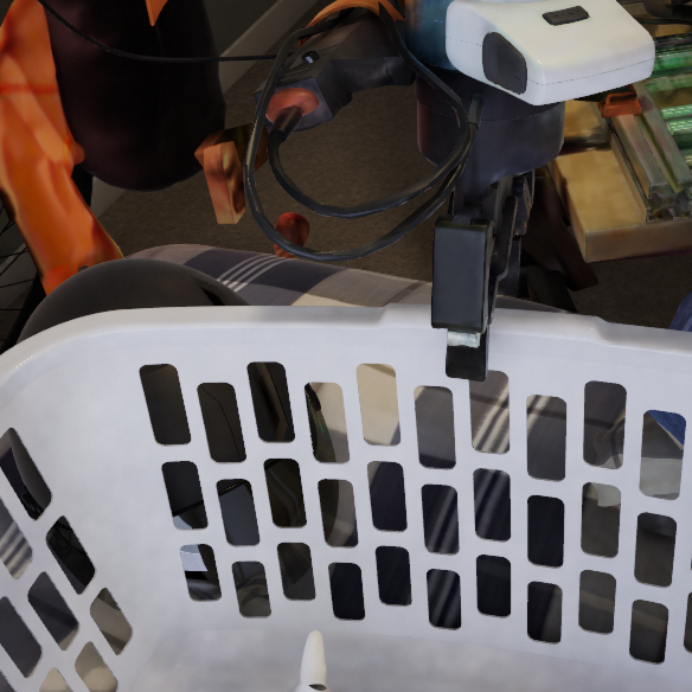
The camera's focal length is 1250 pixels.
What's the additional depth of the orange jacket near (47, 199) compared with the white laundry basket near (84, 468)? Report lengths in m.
0.596 metres.
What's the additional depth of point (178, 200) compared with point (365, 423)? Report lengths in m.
1.487 metres.
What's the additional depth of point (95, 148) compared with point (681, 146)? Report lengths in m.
0.343 metres.
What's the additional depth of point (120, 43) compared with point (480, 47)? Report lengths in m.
0.770 metres.
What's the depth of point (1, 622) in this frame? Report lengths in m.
0.880 metres.
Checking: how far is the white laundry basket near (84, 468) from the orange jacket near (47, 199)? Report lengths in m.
0.662 metres.
